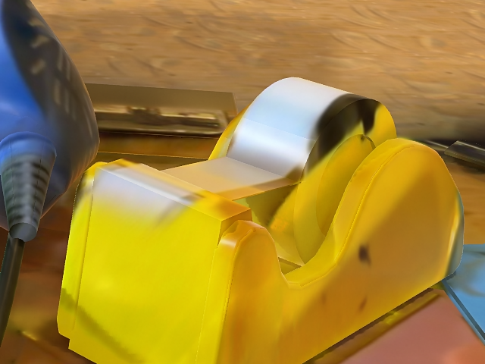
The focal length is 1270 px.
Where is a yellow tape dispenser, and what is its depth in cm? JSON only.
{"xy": [382, 211], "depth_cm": 29.5}
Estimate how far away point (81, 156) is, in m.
0.313
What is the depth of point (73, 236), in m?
0.275
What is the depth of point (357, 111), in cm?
29.7
